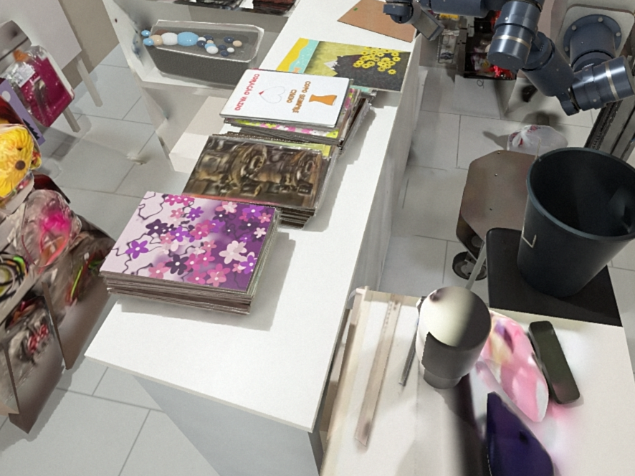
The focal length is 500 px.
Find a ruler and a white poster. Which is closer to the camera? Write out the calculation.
Ruler: at (370, 401), depth ≈ 88.4 cm
White poster: at (309, 94), depth ≈ 129.3 cm
Depths: 88.4 < 129.3
Answer: ruler
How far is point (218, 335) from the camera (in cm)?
96.0
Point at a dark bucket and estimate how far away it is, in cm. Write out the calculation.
Pixel: (613, 208)
Edge pixels: (574, 293), (600, 151)
Span in the image = sqrt((600 - 574)^2 + (293 - 151)^2) = 144 px
Physical span ≈ 38.6 cm
Depth = focal length * physical span / span in the image = 500 * 38.6 / 144 = 134.0 cm
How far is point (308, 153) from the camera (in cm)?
119.9
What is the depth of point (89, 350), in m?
0.94
